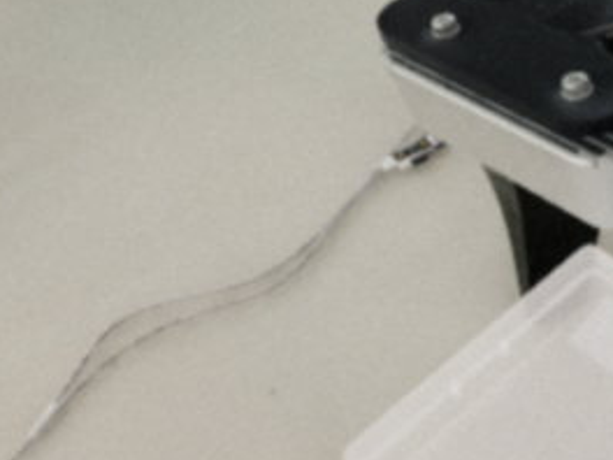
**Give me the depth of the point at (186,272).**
48.2 cm

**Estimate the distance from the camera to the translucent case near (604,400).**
34.7 cm

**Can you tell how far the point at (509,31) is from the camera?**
27.4 cm

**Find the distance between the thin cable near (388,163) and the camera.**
48.4 cm

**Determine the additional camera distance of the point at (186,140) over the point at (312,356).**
10.4 cm

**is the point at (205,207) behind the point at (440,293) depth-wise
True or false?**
true

